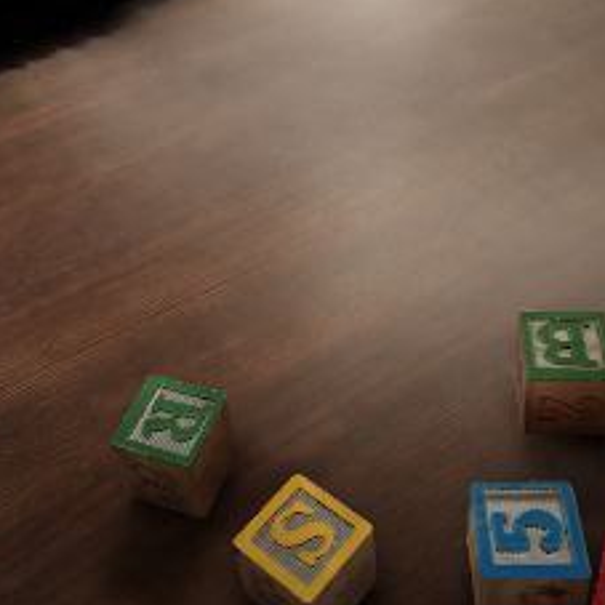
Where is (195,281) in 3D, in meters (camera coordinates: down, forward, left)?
(-0.010, 0.398, 0.046)

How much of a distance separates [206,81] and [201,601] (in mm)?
295

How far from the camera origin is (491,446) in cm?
33.1

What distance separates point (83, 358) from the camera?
0.374 metres

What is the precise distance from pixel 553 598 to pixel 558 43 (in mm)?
322

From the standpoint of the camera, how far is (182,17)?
0.556 m

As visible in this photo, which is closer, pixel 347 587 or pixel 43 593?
pixel 347 587

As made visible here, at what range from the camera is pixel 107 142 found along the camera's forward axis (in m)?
0.473

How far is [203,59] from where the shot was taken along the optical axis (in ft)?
1.706

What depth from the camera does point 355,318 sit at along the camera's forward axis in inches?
14.79

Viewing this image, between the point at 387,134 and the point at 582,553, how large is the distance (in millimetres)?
242

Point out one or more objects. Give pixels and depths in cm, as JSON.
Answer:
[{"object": "wooden block", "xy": [310, 595], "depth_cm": 26.8}]

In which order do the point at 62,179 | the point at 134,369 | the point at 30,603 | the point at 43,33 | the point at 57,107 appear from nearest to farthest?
the point at 30,603 < the point at 134,369 < the point at 62,179 < the point at 57,107 < the point at 43,33

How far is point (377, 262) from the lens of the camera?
15.59 inches

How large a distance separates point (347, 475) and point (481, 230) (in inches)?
5.22

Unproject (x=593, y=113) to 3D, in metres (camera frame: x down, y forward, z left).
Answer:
(-0.093, 0.452, -0.142)

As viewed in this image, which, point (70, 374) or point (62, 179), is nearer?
point (70, 374)

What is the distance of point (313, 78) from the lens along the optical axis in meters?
0.496
